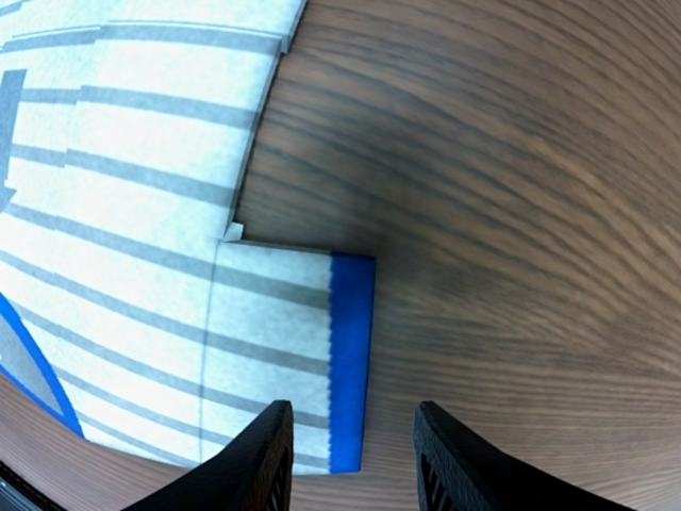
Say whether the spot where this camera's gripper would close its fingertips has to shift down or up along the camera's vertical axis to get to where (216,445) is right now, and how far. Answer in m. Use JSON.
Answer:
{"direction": "down", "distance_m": 0.040}

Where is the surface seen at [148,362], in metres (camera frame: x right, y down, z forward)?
(-0.079, 0.044, 0.118)

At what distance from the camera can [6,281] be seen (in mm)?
111

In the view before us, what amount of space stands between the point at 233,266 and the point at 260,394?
0.051m

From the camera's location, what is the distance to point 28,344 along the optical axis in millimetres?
119

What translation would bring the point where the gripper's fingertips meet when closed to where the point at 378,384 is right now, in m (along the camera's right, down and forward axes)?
(0.011, 0.005, 0.039)

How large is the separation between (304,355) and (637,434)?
231 millimetres

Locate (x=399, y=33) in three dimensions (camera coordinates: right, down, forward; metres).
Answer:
(0.020, -0.075, 0.095)

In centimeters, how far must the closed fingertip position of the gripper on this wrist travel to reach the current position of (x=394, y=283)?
4.9

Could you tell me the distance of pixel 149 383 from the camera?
0.395 ft

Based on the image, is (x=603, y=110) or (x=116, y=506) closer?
(x=603, y=110)

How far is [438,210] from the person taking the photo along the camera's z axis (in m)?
0.109

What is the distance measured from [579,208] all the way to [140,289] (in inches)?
6.76

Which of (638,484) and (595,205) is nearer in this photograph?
(595,205)

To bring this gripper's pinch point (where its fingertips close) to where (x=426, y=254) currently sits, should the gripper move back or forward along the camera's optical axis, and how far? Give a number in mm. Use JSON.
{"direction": "forward", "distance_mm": 27}

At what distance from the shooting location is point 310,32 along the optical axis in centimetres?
9.5

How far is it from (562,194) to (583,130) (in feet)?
0.093

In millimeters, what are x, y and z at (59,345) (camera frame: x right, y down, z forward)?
(-137, 44, 118)

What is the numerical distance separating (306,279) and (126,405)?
0.110 meters

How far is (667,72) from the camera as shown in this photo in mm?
91

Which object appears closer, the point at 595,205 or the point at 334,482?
the point at 595,205

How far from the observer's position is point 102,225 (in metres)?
0.105

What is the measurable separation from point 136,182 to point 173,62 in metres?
0.044

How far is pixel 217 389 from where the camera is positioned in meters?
0.120

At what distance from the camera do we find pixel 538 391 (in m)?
0.126
